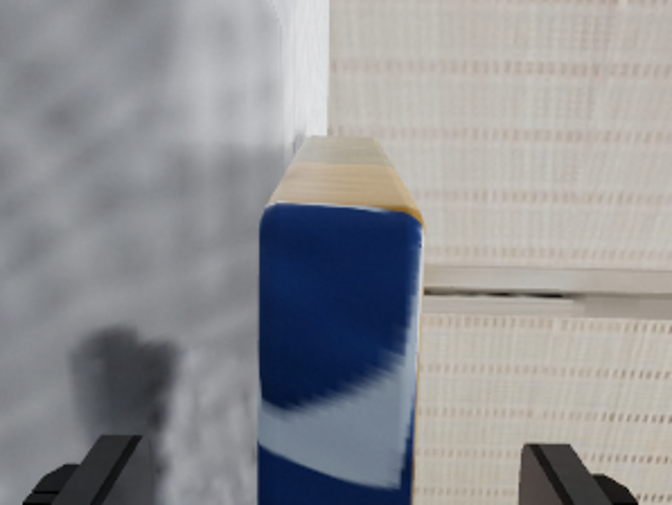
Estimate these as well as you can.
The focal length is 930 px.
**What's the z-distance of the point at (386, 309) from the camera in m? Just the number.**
0.123

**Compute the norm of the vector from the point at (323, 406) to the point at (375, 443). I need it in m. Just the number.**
0.009

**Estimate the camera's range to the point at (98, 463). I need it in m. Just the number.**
0.134

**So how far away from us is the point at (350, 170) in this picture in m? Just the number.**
0.171

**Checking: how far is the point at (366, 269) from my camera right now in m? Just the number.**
0.122

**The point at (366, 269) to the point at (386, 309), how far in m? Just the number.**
0.006

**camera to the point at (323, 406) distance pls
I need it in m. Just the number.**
0.125

